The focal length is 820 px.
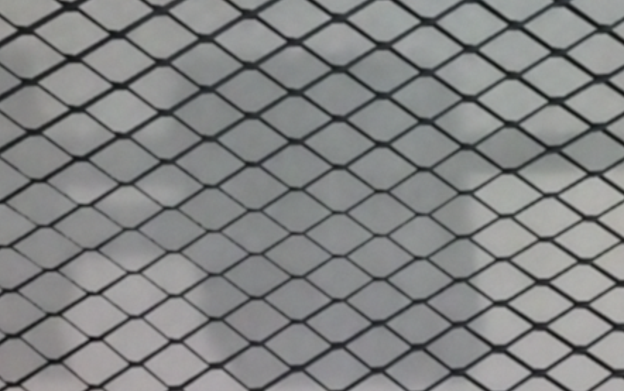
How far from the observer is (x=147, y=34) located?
0.527ft

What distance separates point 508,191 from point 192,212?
6.3 centimetres

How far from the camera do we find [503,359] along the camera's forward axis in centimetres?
17.0

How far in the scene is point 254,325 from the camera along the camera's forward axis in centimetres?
17.3

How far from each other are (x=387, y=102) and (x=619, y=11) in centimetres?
4.8

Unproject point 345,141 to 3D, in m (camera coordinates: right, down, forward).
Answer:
(0.007, -0.011, 0.162)

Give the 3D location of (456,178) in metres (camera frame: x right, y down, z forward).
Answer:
(0.029, -0.003, 0.162)

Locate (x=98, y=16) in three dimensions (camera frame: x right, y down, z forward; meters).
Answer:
(-0.040, -0.034, 0.161)

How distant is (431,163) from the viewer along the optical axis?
0.530ft

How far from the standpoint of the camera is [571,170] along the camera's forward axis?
0.522 feet

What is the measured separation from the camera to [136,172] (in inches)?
6.59

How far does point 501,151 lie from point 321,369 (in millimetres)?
59

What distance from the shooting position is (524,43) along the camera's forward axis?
6.07 inches

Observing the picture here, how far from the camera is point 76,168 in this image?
0.17 metres

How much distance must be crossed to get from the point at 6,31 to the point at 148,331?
0.213 ft

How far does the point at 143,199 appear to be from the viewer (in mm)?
169
